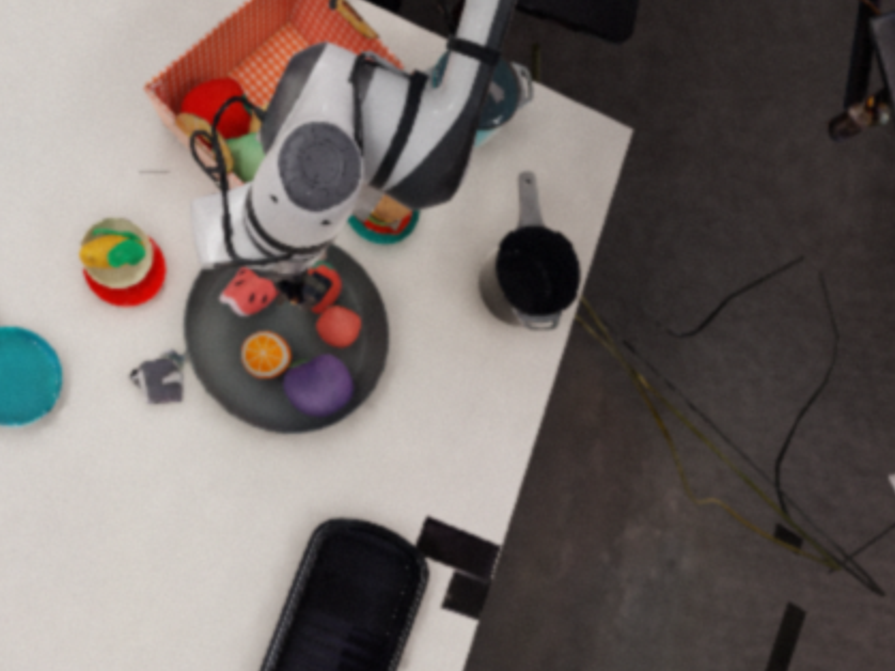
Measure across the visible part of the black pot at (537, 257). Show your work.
Real span ≈ 10.9 cm
Edges: (501, 240), (580, 273)
Span in pixels = √((580 − 501)² + (273 − 240)²) = 86 px
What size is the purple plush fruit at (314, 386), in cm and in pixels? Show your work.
Real span ≈ 7.6 cm
Edges: (290, 399), (347, 370)
Span in pixels = √((347 − 290)² + (399 − 370)²) = 64 px
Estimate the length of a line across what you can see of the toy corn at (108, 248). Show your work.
Real span ≈ 7.3 cm
Edges: (81, 248), (144, 248)
Span in pixels = 144 − 81 = 63 px
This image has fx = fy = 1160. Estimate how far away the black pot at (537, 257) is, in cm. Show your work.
Depth = focal length × real span ÷ span in pixels = 1160 × 10.9 ÷ 86 = 147.0 cm
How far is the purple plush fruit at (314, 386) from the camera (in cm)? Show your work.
Depth = focal length × real span ÷ span in pixels = 1160 × 7.6 ÷ 64 = 137.8 cm
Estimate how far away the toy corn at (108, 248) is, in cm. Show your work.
Depth = focal length × real span ÷ span in pixels = 1160 × 7.3 ÷ 63 = 134.4 cm
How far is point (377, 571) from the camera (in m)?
1.419
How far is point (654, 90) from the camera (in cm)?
248.7
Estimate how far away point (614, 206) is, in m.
2.429
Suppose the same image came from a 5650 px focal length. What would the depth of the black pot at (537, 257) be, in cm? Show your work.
Depth = focal length × real span ÷ span in pixels = 5650 × 10.9 ÷ 86 = 716.1 cm
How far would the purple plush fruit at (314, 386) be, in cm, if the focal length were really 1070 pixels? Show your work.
Depth = focal length × real span ÷ span in pixels = 1070 × 7.6 ÷ 64 = 127.1 cm
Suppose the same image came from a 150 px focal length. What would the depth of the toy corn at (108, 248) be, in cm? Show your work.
Depth = focal length × real span ÷ span in pixels = 150 × 7.3 ÷ 63 = 17.4 cm
